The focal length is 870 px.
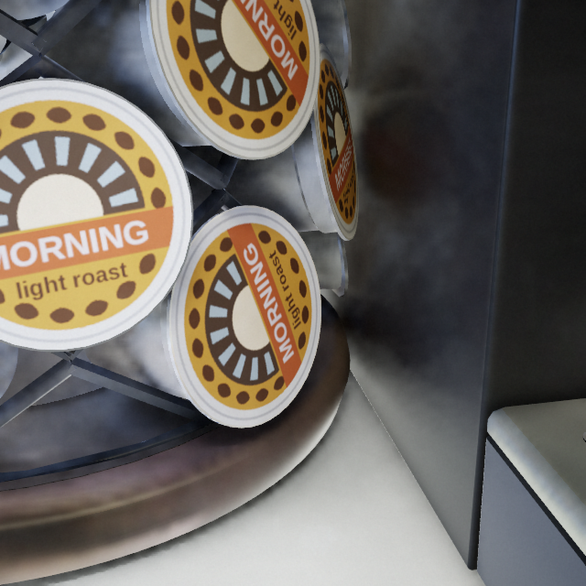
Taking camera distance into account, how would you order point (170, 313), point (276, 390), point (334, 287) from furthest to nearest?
point (334, 287), point (276, 390), point (170, 313)

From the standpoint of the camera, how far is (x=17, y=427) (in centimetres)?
20.7

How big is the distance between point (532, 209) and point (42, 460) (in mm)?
119

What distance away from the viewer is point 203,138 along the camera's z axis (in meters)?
0.168

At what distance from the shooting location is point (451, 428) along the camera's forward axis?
7.54 inches

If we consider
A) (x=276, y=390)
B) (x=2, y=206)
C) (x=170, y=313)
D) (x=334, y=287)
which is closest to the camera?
(x=2, y=206)

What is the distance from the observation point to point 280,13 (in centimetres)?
18.4

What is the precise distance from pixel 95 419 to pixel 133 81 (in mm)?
84

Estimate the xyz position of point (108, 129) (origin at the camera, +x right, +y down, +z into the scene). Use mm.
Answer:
(-34, -31, 162)

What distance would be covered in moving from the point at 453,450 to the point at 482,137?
7.0 centimetres

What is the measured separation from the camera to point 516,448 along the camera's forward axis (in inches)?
6.34

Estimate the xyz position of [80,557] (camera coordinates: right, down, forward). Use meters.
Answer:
(-0.045, 0.056, 0.182)

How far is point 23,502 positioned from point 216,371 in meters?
0.048

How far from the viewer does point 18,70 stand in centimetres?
15.9

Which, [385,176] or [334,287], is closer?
[385,176]

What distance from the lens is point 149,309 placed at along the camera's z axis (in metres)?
0.167

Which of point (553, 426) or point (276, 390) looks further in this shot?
point (276, 390)

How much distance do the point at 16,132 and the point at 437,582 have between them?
0.126 metres

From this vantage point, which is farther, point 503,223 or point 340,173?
point 340,173

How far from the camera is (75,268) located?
0.161m

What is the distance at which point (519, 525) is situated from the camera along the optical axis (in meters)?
0.162

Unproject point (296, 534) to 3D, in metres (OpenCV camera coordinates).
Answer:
(0.001, 0.056, 0.202)

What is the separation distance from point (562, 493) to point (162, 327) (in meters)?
0.087
